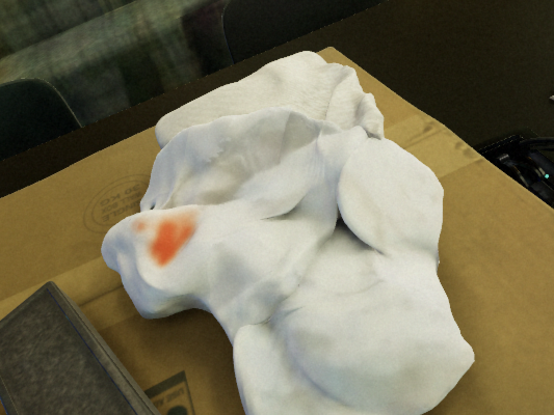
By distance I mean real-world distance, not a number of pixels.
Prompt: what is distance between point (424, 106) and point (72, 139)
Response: roughly 729 millimetres

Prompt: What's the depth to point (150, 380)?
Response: roughly 251 millimetres

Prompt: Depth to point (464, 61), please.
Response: roughly 827 millimetres

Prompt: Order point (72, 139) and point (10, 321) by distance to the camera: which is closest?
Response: point (10, 321)

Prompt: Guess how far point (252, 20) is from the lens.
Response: roughly 1180 millimetres

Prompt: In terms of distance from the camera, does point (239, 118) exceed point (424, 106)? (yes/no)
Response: no

